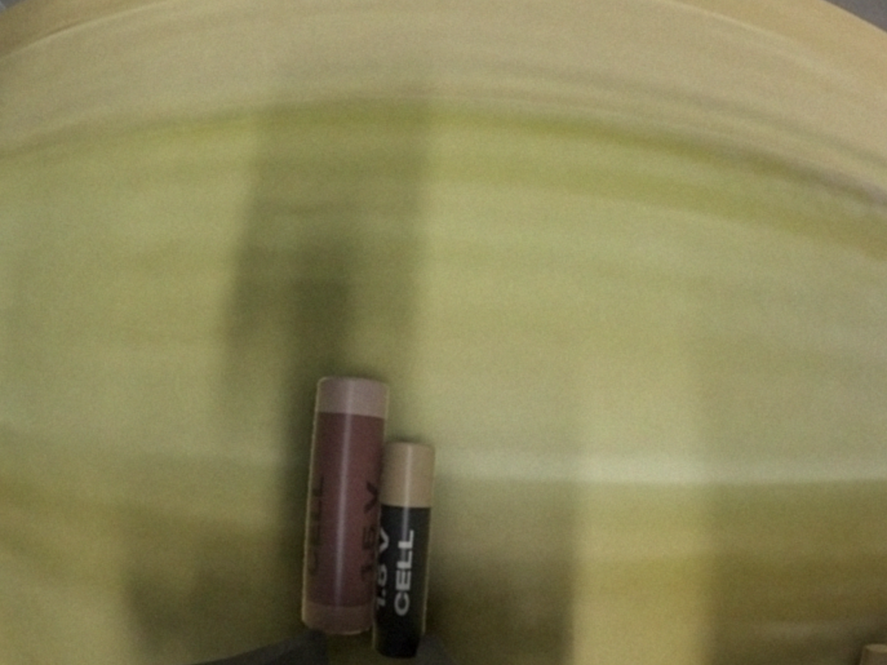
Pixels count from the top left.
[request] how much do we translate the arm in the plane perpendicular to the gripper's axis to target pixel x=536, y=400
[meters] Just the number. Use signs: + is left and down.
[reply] (-0.034, -0.053)
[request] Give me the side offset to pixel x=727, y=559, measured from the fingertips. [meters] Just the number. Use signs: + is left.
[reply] -0.081
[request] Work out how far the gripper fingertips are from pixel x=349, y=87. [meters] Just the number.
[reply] 0.141
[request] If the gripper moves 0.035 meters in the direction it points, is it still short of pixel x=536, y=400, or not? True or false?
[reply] false
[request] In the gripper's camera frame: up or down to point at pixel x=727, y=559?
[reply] up
